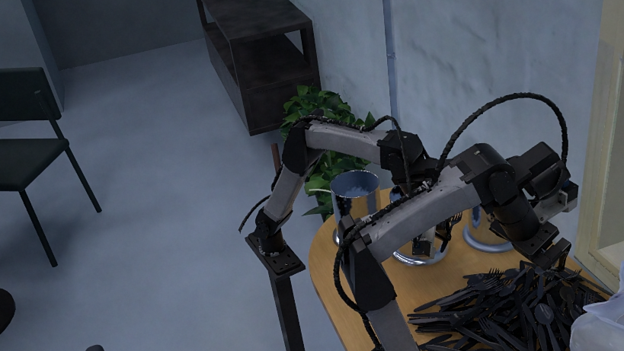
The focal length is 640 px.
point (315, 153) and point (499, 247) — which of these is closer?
point (315, 153)

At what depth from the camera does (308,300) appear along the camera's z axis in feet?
8.58

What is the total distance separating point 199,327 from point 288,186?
1288 mm

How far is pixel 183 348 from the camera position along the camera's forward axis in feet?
8.15

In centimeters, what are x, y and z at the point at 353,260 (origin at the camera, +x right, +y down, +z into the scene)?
(6.1, 12.5, 93.4)

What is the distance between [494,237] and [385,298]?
0.69 metres

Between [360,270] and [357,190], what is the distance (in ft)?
2.61

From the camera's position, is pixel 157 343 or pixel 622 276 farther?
pixel 157 343

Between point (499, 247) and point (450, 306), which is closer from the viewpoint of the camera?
point (450, 306)

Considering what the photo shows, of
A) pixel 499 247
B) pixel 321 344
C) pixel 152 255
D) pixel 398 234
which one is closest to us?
pixel 398 234

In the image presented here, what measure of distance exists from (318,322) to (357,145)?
135.6 centimetres

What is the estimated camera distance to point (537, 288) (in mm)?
1439

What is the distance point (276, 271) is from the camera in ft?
5.28

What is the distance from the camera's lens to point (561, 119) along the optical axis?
99.5 cm

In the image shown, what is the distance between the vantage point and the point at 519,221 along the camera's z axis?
992 millimetres

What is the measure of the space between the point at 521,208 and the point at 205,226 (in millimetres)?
2354

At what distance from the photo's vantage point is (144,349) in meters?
2.51

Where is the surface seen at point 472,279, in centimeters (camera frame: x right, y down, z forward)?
(37.8, 24.5, 148.6)

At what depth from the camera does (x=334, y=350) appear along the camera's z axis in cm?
236.6

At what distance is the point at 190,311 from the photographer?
8.714 ft

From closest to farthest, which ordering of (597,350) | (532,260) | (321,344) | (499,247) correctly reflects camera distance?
(532,260), (597,350), (499,247), (321,344)

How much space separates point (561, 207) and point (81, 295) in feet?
7.70

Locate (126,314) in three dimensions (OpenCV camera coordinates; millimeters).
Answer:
(-780, 586, 2695)
